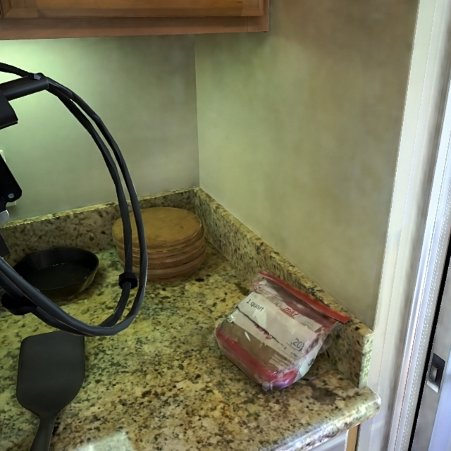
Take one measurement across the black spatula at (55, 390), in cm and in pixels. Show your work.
Real span ≈ 9.0 cm
Endpoints: (16, 390), (79, 390)
Apparent span = 79 − 16 = 63 px
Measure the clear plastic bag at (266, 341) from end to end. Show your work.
Real span ≈ 15.8 cm
Endpoints: (243, 372), (305, 292)
Apparent span = √((305 − 243)² + (372 − 292)²) = 101 px
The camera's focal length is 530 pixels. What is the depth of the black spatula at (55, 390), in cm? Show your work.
Distance from the camera = focal length × real span / apparent span = 530 × 9.0 / 63 = 75.7 cm
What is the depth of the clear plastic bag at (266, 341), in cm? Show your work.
Distance from the camera = focal length × real span / apparent span = 530 × 15.8 / 101 = 82.9 cm
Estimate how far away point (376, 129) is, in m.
0.671
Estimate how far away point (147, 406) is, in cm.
75.0
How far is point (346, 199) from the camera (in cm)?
75.7
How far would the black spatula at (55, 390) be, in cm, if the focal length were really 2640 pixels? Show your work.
Distance from the camera = focal length × real span / apparent span = 2640 × 9.0 / 63 = 377.1 cm
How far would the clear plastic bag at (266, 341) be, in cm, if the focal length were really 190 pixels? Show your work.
Distance from the camera = focal length × real span / apparent span = 190 × 15.8 / 101 = 29.7 cm
